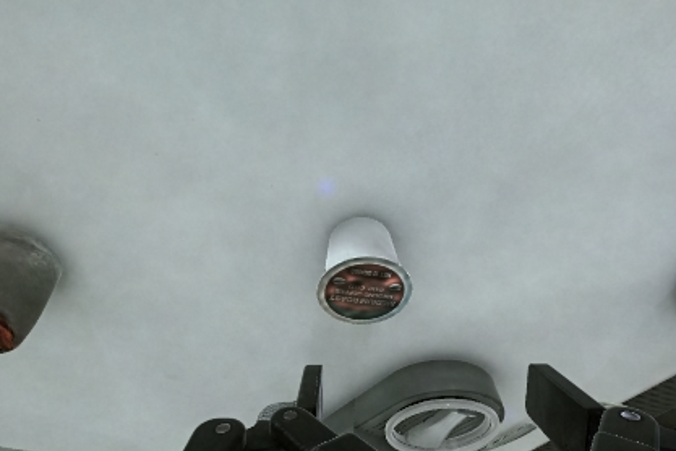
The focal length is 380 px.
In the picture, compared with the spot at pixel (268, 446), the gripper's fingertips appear higher.
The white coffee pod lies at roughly 18.8 cm from the camera.
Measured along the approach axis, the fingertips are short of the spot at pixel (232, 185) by 5.3 cm.
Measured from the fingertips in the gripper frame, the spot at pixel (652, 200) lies 13.8 cm to the right, 7.4 cm up and 6.7 cm forward.
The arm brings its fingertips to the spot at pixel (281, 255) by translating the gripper 7.2 cm to the left, 4.0 cm up and 8.0 cm forward.
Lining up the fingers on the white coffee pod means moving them 1.7 cm to the left and 3.7 cm up.
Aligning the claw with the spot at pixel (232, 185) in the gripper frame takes 9.4 cm to the left and 8.2 cm up.
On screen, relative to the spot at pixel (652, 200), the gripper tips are lower.
